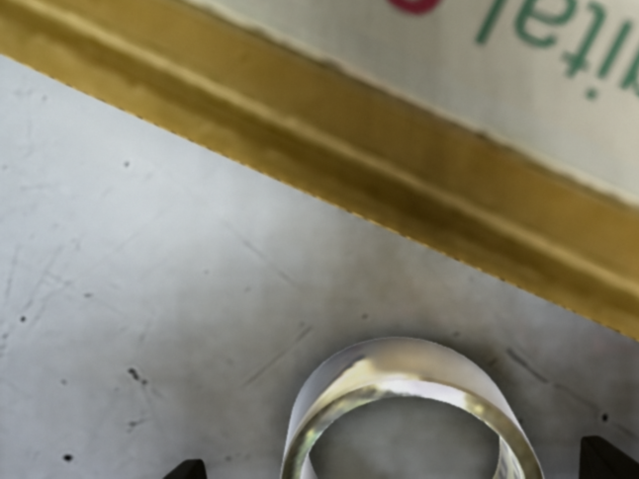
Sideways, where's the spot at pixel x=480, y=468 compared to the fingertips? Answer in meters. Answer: 0.018 to the right
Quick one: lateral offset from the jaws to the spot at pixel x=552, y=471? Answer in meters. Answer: 0.033 to the right
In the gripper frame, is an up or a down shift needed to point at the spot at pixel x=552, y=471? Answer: down
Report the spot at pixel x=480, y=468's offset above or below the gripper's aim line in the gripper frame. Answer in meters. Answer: 0.016 down
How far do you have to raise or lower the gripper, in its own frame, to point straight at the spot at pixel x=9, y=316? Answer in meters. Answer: 0.014 up
